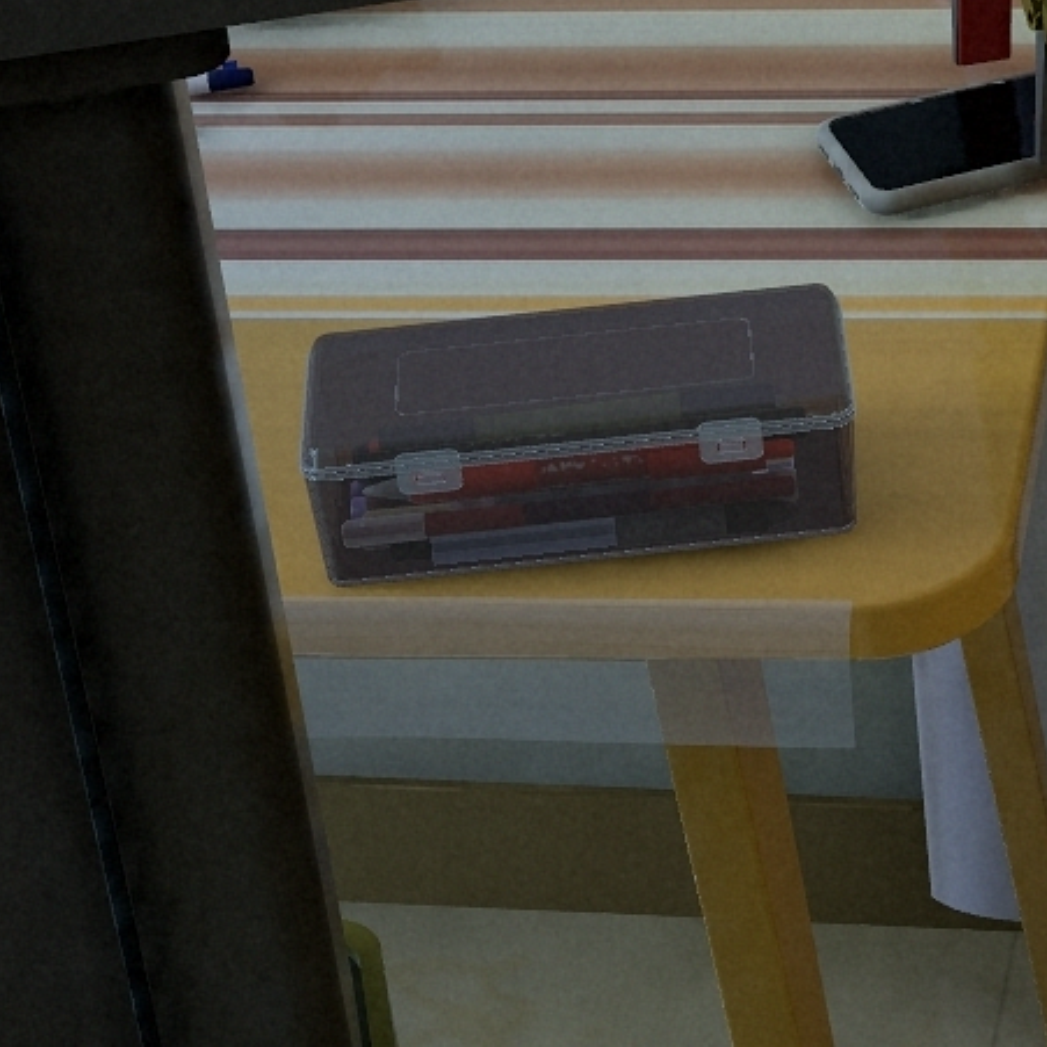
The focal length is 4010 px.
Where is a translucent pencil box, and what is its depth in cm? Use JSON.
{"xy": [507, 490], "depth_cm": 133.6}
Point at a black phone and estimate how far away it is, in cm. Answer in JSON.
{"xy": [915, 168], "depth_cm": 155.8}
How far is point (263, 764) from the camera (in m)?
0.924
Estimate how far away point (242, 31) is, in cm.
171.0
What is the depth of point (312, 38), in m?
1.702
